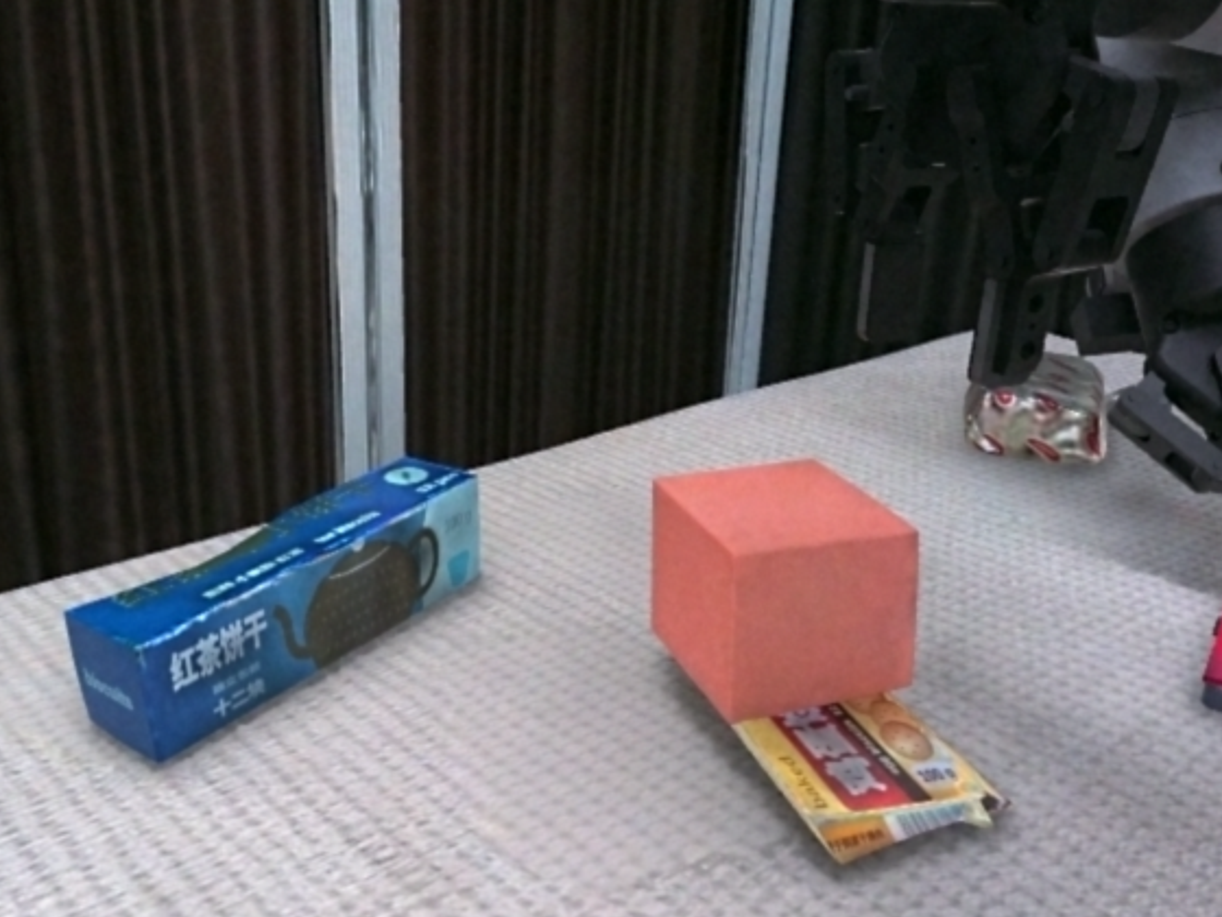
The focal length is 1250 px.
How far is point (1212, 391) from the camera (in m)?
0.59
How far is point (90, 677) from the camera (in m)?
0.47
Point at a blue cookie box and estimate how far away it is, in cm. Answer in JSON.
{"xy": [341, 588], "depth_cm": 53.1}
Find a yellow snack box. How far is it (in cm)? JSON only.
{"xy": [891, 782], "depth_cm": 43.2}
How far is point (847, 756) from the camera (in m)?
0.44
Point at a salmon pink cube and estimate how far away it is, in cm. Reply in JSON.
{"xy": [732, 586], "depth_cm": 43.7}
